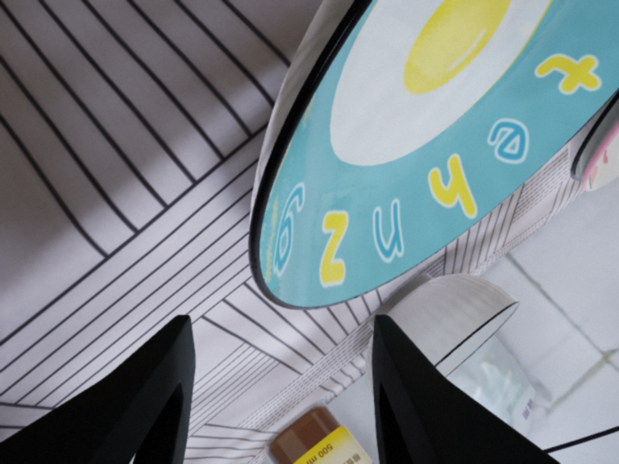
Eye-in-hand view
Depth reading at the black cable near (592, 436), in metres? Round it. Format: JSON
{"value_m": 0.46}
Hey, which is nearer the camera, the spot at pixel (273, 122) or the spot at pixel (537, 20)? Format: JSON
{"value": "spot at pixel (273, 122)"}
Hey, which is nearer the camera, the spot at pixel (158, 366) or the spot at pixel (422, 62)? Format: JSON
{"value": "spot at pixel (158, 366)"}
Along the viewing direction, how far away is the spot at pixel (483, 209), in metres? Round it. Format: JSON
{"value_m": 0.27}
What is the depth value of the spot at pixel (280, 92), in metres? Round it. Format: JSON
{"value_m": 0.13}
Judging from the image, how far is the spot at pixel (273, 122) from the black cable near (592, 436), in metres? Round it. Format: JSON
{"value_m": 0.43}
